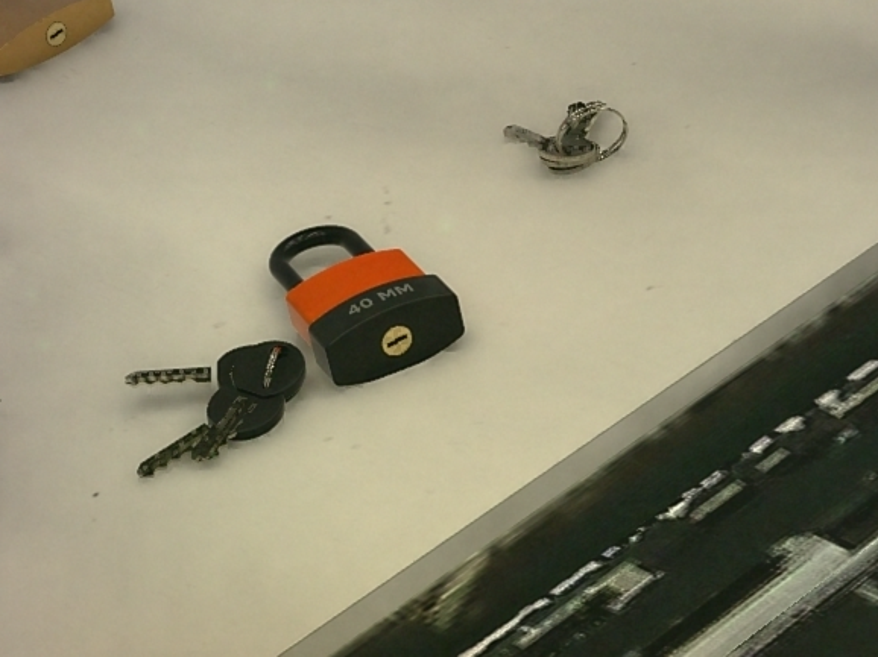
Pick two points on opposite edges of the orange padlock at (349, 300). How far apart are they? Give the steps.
Physical size ≈ 4.5 cm
Opposite edges: (293, 325), (421, 270)
Apparent size = √((421 - 293)² + (325 - 270)²) = 139 px
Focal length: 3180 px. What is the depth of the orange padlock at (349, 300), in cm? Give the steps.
Distance from the camera = focal length × physical size / apparent size = 3180 × 4.5 / 139 = 102.9 cm
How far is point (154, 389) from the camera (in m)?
1.014
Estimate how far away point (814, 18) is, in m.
1.163
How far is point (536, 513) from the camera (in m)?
0.942
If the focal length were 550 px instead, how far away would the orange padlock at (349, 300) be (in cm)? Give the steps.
Distance from the camera = focal length × physical size / apparent size = 550 × 4.5 / 139 = 17.8 cm
